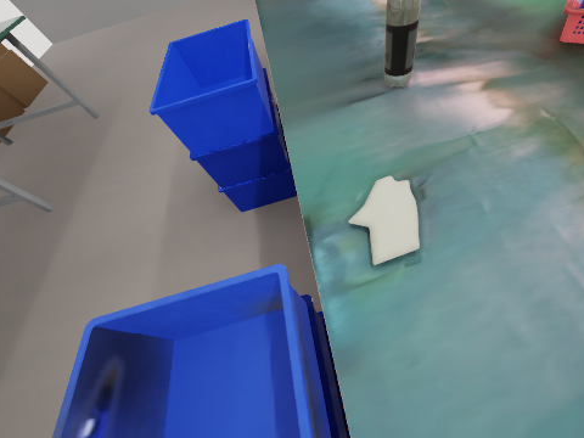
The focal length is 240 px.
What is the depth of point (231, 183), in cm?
122.2
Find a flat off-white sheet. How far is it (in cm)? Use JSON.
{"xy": [393, 226], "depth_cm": 36.8}
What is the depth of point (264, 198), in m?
1.37
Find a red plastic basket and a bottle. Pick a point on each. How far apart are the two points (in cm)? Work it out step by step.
Red plastic basket: at (573, 17), depth ≈ 51.5 cm
Bottle: at (398, 65), depth ≈ 52.3 cm
Difference in the image plane ≈ 38.2 cm
Depth difference = 52.3 - 51.5 = 0.8 cm
Straight-line distance = √(difference in the image plane² + depth difference²) = √(38.2² + 0.8²) = 38.2 cm
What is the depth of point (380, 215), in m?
0.38
